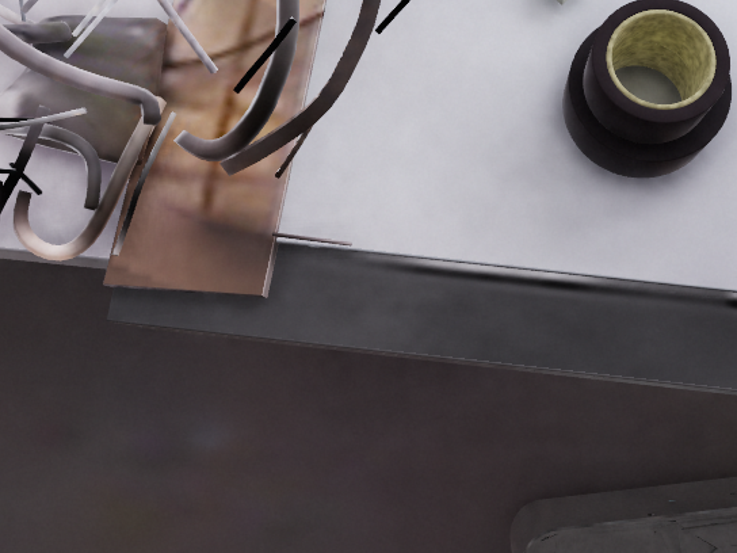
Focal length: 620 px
how far is the spot at [271, 281] from the black tape roll at [698, 48] in real life
[centimeters] 18.1
Farther one, the black tape roll at [698, 48] or the spot at [152, 86]? spot at [152, 86]
Distance between the spot at [92, 149] and the spot at [638, 175] please
[centimeters] 20.9
camera distance: the spot at [287, 237] less than the spot at [343, 57]? No
The spot at [329, 323] is how far from the camera, in centimeters? 24.5
